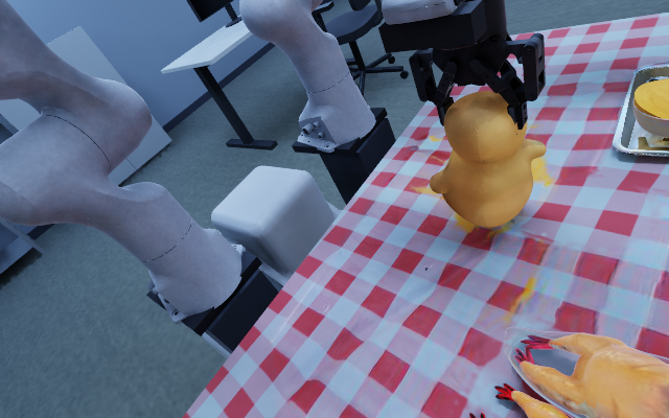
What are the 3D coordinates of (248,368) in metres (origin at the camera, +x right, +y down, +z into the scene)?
(-0.131, 0.243, 0.578)

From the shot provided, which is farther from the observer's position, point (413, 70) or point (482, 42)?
point (413, 70)

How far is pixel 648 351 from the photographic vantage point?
0.391 m

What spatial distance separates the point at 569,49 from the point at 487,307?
0.683m

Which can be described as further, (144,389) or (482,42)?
(144,389)

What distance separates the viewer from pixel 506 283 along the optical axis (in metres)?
0.508

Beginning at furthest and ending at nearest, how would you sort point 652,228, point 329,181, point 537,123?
point 329,181 > point 537,123 > point 652,228

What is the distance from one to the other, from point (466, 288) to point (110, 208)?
512 mm

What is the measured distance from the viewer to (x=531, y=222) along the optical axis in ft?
1.843

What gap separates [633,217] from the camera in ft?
1.647

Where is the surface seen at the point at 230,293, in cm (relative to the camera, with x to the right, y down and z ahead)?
(-19.0, 15.3, 69.2)

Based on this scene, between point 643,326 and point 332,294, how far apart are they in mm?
394

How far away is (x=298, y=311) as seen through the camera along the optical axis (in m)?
0.619

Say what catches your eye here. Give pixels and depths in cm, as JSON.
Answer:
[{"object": "beige bowl", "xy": [661, 124], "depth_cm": 53.1}, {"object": "yellow rubber chicken", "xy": [535, 408], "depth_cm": 34.1}, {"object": "yellow plush toy", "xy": [468, 185], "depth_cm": 48.9}]

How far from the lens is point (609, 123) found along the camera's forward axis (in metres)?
0.639

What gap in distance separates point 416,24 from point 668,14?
817 mm

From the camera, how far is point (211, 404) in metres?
0.558

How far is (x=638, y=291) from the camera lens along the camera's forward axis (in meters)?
0.436
